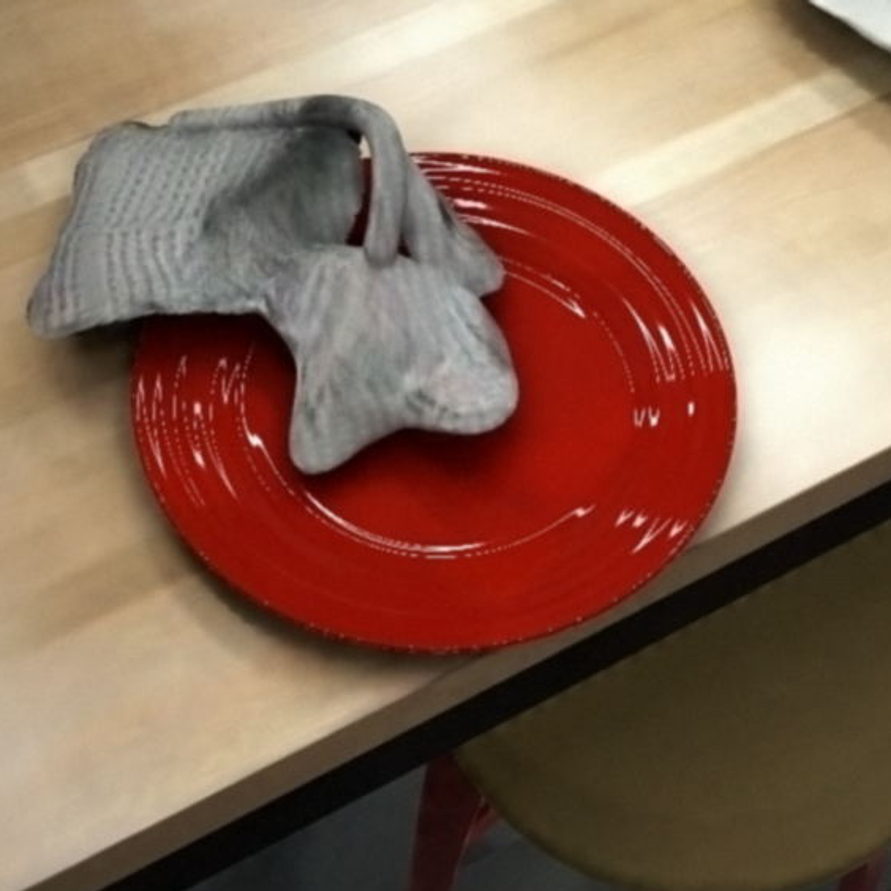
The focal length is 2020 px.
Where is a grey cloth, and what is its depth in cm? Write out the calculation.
Position in the image: (244, 196)
Edges: (82, 154), (518, 380)
Apparent size = sqrt((518 - 82)**2 + (380 - 154)**2) = 491 px
Actual size ~ 23.0 cm
Distance from the camera = focal length * actual size / apparent size = 2020 * 23.0 / 491 = 94.6 cm
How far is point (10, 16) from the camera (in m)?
0.99
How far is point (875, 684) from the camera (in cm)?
121.6
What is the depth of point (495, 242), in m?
0.94
